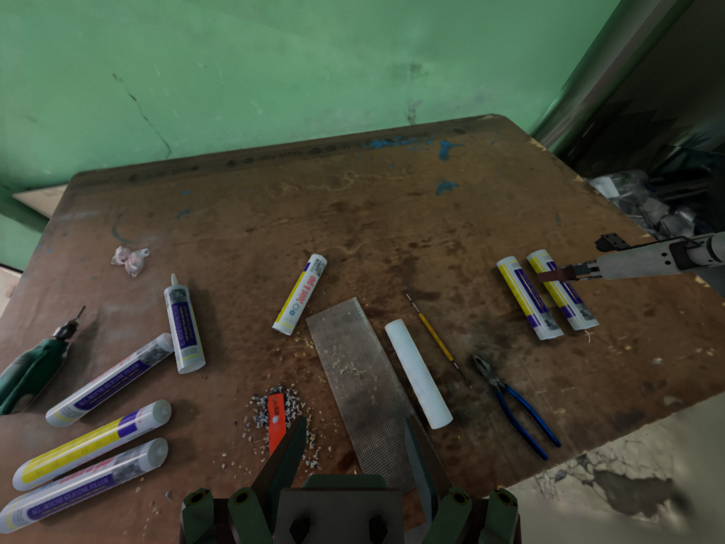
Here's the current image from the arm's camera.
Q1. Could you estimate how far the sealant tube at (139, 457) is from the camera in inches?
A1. Somewhere near 14.7 inches.

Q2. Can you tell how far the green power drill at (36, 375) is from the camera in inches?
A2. The camera is 17.4 inches from the green power drill at (36, 375).

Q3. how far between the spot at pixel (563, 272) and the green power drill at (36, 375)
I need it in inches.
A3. roughly 42.5 inches

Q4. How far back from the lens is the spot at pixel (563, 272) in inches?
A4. About 15.3 inches from the camera.

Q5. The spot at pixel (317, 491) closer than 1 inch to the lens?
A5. no

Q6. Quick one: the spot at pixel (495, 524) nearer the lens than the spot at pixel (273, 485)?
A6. yes

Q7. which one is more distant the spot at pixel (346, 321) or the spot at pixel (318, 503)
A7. The spot at pixel (346, 321) is the farther one.

